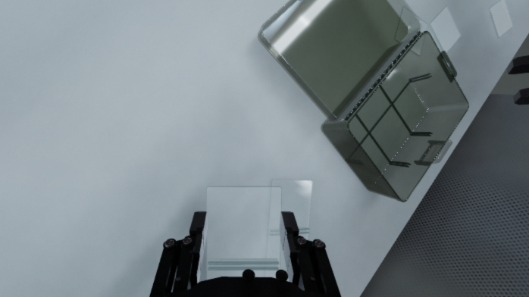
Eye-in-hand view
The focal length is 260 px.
In the photo, the grey clear plastic box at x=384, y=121 is found to the right of the gripper.
The camera is separated from the grey clear plastic box by 33.3 cm.
The gripper's vertical error to the grey clear plastic box, expressed in its own frame, is 0.7 cm up.
